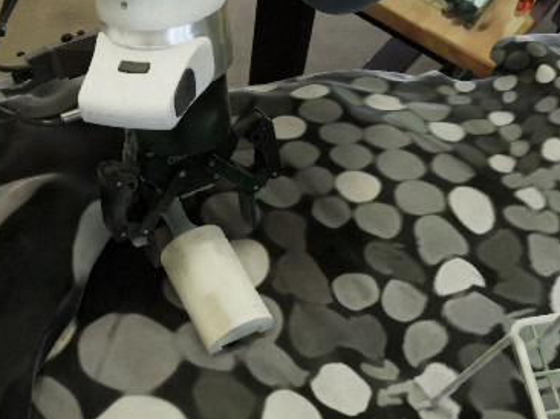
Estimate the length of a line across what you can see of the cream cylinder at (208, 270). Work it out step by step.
True size ≈ 6.1 cm
Opposite edges: (174, 288), (237, 255)
Size in pixels = sqrt((237 - 174)^2 + (288 - 255)^2) = 71 px
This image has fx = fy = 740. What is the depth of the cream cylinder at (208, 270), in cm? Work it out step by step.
Distance = focal length * true size / size in pixels = 740 * 6.1 / 71 = 63.6 cm
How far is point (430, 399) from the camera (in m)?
0.621
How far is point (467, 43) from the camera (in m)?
0.878
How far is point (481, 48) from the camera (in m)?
0.876
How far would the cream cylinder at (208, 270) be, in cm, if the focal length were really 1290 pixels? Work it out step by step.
Distance = focal length * true size / size in pixels = 1290 * 6.1 / 71 = 110.8 cm
